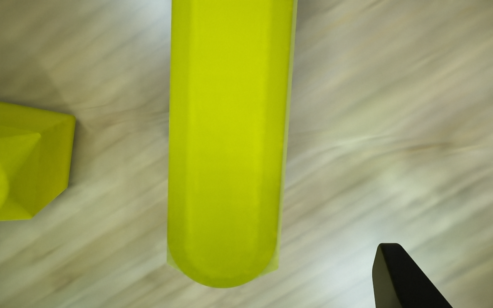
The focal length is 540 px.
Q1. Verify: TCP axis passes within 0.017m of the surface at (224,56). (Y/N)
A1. N

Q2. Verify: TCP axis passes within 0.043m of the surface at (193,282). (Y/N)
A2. N

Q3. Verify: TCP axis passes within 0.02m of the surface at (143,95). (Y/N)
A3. N

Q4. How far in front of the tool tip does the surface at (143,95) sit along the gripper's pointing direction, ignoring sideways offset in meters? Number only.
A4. 0.109

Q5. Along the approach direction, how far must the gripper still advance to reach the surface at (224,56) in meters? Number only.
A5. 0.032

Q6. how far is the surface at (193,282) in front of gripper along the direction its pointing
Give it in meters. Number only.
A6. 0.071

